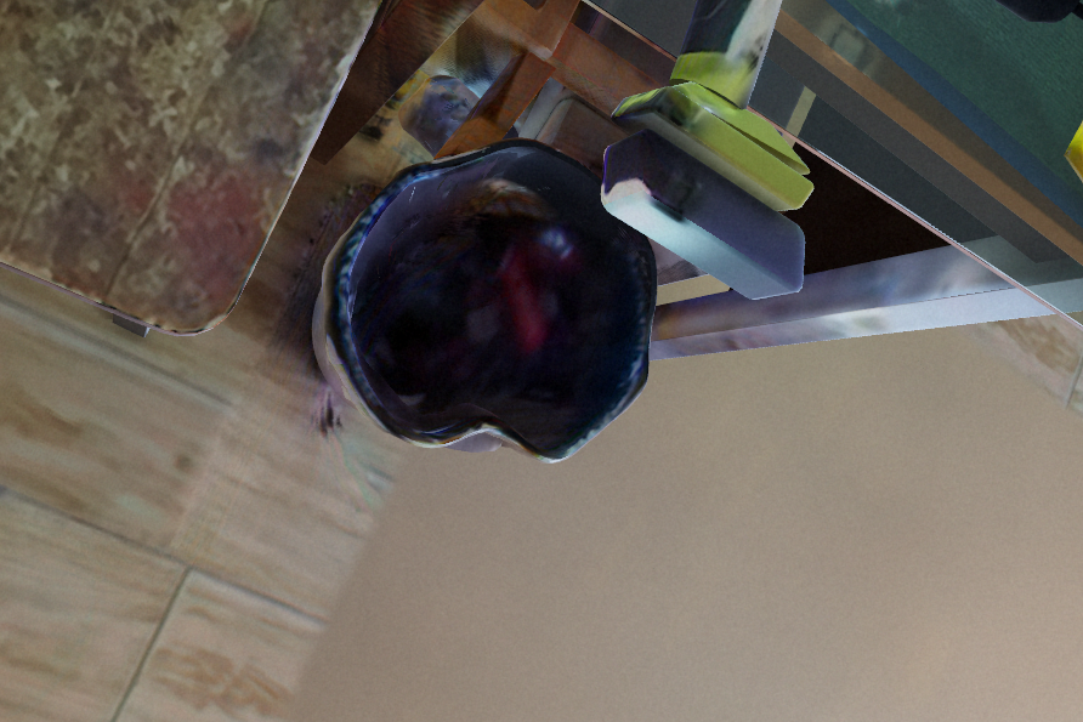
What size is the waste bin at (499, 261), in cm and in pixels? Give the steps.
Actual size ≈ 27.7 cm
Edges: (321, 272), (654, 316)
Apparent size = √((654 − 321)² + (316 − 272)²) = 336 px
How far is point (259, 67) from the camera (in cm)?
73.4
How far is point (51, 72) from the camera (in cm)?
68.0
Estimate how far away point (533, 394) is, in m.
1.063
